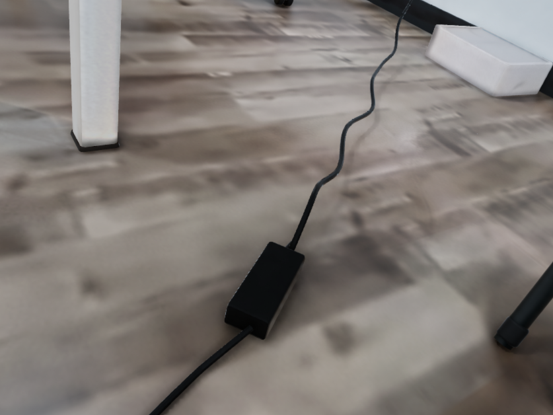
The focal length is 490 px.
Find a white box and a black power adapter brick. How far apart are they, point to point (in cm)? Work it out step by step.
White box: at (468, 59), depth: about 127.1 cm
Black power adapter brick: at (263, 282), depth: about 50.4 cm
Gap across the image: about 64.2 cm
Depth gap = 127.1 - 50.4 = 76.7 cm
Straight-line distance = sqrt(gap across the image^2 + depth gap^2) = sqrt(64.2^2 + 76.7^2) = 100.0 cm
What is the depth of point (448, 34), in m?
1.31
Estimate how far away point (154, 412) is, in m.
0.39
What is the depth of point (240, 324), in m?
0.48
